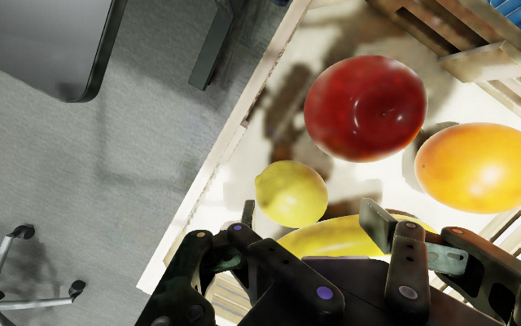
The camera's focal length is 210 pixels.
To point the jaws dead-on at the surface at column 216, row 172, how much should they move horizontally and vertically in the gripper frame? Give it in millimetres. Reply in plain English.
Aligning the claw with the surface at column 216, row 172 in the tool frame takes 77 mm left and 15 mm up.
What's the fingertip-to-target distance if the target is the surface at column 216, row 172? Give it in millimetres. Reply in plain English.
About 87 mm straight-line.
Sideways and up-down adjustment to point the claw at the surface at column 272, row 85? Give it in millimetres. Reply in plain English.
25 mm left and 93 mm up, then it's aligned.
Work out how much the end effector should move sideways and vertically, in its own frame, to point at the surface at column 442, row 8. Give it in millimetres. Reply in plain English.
To line the gripper up with the surface at column 442, row 8 in its own frame, it should move 87 mm right and 138 mm up.
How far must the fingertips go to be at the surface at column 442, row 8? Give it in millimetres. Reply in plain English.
I estimate 163 mm.
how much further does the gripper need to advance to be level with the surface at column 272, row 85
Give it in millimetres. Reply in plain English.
38 mm along the approach axis.
